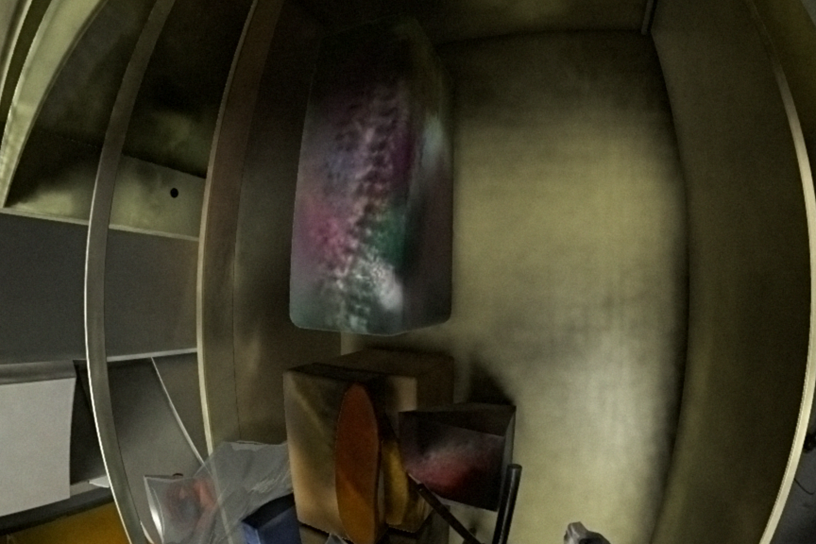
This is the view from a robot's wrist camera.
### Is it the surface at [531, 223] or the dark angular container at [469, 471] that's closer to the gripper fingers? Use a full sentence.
Out of the surface at [531, 223] and the dark angular container, the TCP is closer to the dark angular container.

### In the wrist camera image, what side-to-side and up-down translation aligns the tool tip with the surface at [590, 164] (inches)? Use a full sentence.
Pointing the fingers straight at the surface at [590, 164] calls for a shift of 4.6 inches to the right and 7.0 inches up.

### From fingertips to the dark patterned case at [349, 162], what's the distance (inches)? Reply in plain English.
Straight-line range from the fingertips to the dark patterned case: 8.0 inches.

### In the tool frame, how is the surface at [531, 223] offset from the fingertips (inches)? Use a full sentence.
The hand-frame displacement from the fingertips to the surface at [531, 223] is 2.6 inches to the right, 5.1 inches up and 7.2 inches forward.

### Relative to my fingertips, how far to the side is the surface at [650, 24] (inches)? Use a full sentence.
Relative to the jaws, the side-to-side position of the surface at [650, 24] is 7.5 inches to the right.

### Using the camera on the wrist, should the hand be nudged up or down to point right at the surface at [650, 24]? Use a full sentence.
In the gripper's camera frame, the direction toward the surface at [650, 24] is up.

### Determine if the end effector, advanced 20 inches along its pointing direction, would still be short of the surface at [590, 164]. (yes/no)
no

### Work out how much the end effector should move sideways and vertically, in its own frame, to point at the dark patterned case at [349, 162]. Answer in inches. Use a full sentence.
The sideways and vertical offset from the gripper's axis to the dark patterned case at [349, 162] is 2.5 inches to the left and 6.2 inches up.

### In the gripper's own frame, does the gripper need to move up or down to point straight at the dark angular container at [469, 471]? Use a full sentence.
In the end effector's frame, the vertical direction toward the dark angular container at [469, 471] is down.

